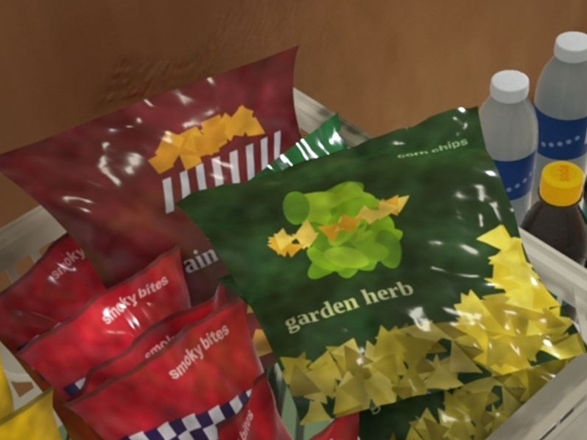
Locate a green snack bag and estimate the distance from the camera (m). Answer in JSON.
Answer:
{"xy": [343, 244], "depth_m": 0.453}

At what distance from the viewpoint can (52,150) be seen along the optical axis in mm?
525

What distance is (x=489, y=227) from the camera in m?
0.452

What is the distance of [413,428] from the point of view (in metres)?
0.452

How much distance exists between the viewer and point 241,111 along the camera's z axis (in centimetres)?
57.4

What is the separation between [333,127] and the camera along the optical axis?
1.930 ft

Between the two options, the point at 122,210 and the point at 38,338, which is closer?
the point at 38,338

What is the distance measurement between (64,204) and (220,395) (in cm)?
14.5

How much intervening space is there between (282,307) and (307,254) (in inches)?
1.19

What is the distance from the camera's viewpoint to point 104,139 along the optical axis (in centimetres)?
54.4

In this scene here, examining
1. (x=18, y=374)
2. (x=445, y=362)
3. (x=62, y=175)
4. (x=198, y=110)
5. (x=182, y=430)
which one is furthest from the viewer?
(x=18, y=374)

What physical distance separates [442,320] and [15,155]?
258 mm

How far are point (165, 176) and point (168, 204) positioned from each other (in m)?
0.018

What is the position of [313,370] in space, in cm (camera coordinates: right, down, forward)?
(0.9, 7.1, 43.2)

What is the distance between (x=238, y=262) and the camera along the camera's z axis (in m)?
0.469

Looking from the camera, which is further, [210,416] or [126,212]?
[126,212]

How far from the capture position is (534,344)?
0.425 meters

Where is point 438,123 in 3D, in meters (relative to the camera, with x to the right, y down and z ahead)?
(0.078, -0.052, 0.491)
